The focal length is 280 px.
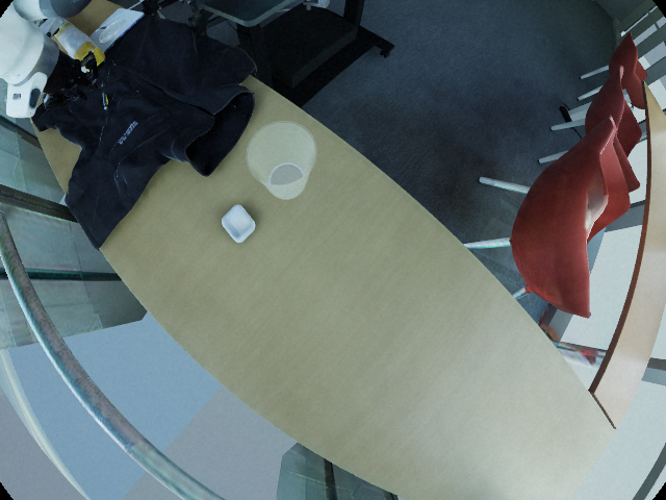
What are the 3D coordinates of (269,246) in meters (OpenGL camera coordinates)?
(-0.102, 0.006, -0.437)

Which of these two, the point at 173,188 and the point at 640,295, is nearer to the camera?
the point at 173,188

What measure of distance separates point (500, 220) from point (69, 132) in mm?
1655

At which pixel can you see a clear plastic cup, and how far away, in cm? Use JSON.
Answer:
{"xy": [272, 153], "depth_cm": 40.8}

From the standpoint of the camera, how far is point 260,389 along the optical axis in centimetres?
41.1

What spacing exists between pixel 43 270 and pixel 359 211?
2.576ft

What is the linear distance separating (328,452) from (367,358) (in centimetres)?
19.5

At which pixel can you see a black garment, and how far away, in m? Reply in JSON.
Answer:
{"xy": [150, 72], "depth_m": 0.440}

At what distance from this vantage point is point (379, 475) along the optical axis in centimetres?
40.7

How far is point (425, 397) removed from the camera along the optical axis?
43.0 cm

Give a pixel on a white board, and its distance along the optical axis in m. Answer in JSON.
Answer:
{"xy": [130, 19], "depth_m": 0.440}

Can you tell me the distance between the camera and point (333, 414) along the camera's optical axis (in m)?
0.416

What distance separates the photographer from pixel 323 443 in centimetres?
40.8

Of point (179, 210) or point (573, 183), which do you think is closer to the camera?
point (179, 210)

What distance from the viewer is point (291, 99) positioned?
1.096 m

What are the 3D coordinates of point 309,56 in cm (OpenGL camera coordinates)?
(-10.4, 85.4, -103.0)

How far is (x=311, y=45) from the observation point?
3.406 ft

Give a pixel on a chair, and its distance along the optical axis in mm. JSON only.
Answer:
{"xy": [566, 209], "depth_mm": 572}

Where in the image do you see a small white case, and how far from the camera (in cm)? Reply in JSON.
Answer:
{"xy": [233, 218], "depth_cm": 41.6}

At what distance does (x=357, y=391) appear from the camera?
0.423m

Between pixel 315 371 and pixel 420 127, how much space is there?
1236 mm
